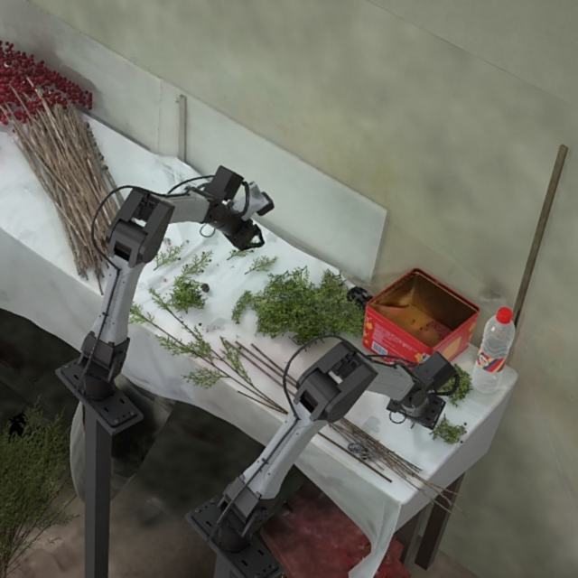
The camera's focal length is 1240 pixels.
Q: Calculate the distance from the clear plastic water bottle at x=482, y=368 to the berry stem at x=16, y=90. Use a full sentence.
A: The distance separating the clear plastic water bottle at x=482, y=368 and the berry stem at x=16, y=90 is roughly 1.43 m.
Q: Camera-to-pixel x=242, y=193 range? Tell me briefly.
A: Pixel x=242, y=193 has a depth from the camera of 3.11 m.
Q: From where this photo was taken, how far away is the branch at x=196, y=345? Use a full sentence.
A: From the look of it, the branch at x=196, y=345 is 2.74 m from the camera.
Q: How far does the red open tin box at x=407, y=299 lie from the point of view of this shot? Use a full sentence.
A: The red open tin box at x=407, y=299 is at a depth of 2.91 m.
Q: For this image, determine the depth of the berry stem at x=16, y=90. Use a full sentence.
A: The berry stem at x=16, y=90 is at a depth of 3.23 m.
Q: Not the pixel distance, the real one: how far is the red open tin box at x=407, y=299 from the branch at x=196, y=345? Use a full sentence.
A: Taking depth into account, the red open tin box at x=407, y=299 and the branch at x=196, y=345 are 0.52 m apart.
